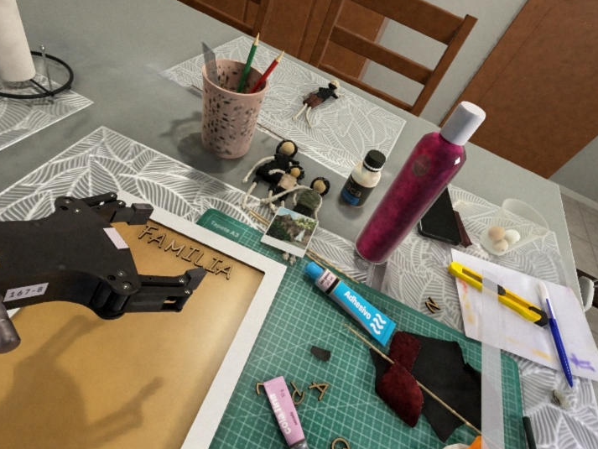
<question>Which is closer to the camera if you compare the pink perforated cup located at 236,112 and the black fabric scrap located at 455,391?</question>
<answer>the black fabric scrap</answer>
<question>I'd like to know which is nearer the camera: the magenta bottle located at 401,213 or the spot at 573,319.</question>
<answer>the magenta bottle located at 401,213</answer>
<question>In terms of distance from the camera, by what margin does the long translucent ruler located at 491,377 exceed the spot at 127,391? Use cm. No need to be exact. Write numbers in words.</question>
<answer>ten centimetres</answer>
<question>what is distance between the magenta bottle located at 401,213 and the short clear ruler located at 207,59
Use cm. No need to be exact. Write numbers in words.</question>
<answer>thirty-one centimetres</answer>
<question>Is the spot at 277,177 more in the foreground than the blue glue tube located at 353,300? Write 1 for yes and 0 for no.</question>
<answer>0</answer>
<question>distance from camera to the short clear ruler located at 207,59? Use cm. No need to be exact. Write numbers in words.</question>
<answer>forty-three centimetres</answer>
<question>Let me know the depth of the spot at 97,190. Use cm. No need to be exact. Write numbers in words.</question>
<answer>forty-three centimetres</answer>
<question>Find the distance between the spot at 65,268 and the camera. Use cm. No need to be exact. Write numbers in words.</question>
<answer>eighteen centimetres</answer>
